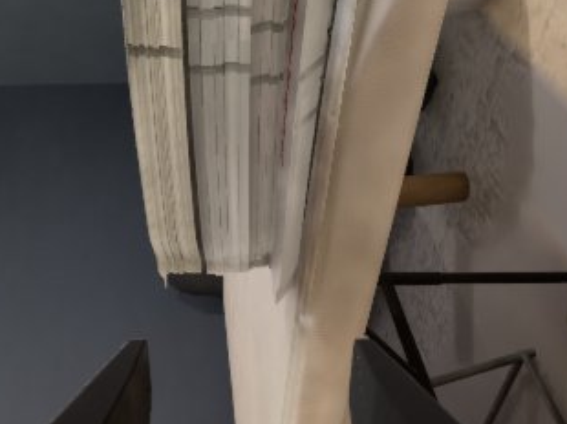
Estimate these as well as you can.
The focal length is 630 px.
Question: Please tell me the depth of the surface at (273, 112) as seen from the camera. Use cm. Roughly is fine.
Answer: The depth is 37 centimetres.

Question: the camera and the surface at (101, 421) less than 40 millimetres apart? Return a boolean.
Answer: false

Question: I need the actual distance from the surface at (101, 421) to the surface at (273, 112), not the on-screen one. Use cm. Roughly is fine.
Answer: Just about 31 centimetres.

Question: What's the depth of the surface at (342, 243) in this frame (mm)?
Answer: That's 399 millimetres.

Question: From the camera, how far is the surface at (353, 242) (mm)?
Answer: It's 399 millimetres away.

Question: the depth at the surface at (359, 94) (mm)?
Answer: The camera is 325 millimetres from the surface at (359, 94).

